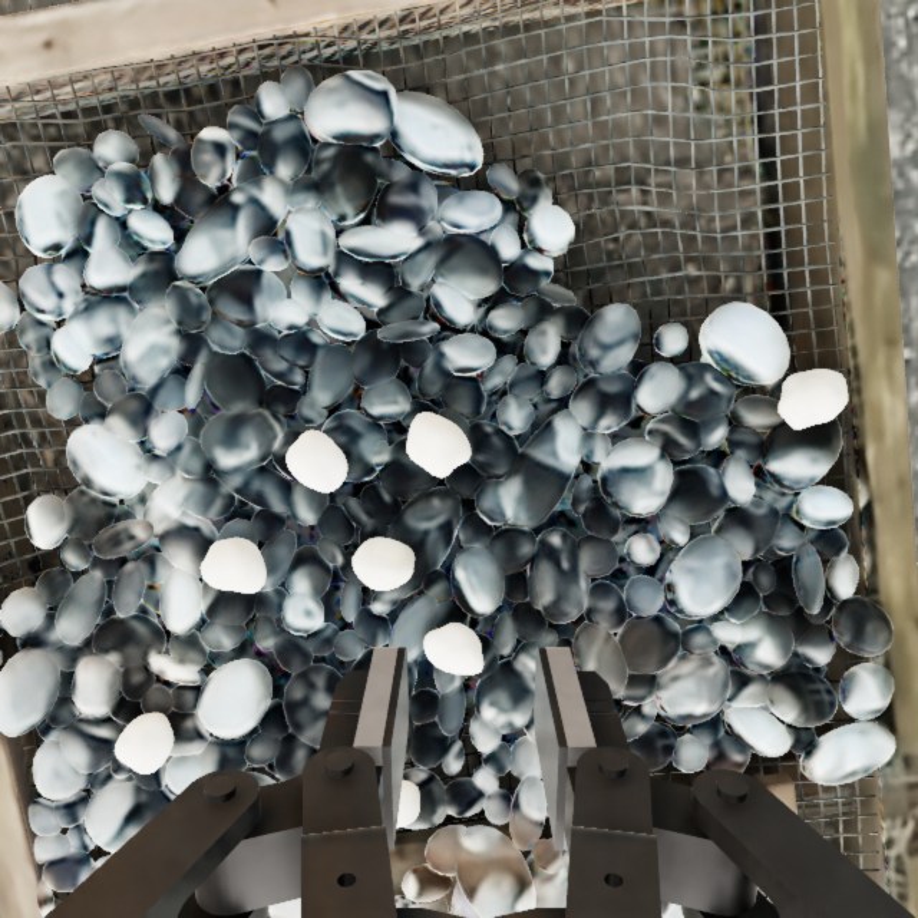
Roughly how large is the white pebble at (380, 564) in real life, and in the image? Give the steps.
True span ≈ 2.3 cm
Endpoints: (352, 564), (414, 564)
Span in pixels = 414 − 352 = 62 px
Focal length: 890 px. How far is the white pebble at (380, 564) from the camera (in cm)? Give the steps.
Distance from the camera = focal length × true span / span in pixels = 890 × 2.3 / 62 = 33.0 cm
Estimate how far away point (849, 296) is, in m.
0.335
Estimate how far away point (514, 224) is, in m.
0.342
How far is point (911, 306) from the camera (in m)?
0.393
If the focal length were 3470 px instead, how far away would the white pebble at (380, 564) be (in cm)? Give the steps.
Distance from the camera = focal length × true span / span in pixels = 3470 × 2.3 / 62 = 128.7 cm
